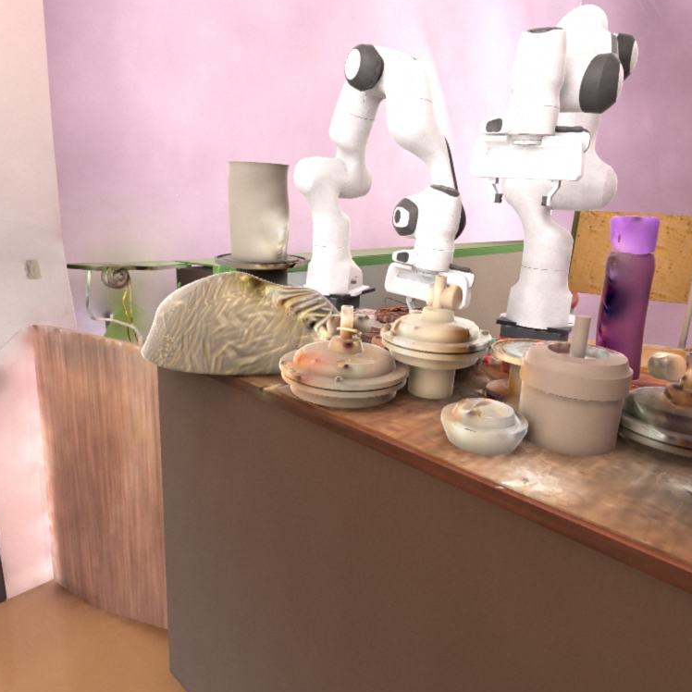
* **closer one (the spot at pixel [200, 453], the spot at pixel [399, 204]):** spot at pixel [200, 453]
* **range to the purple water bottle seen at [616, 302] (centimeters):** 91
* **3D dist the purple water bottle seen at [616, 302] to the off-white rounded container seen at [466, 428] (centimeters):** 45
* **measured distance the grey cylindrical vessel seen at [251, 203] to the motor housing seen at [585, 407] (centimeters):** 61
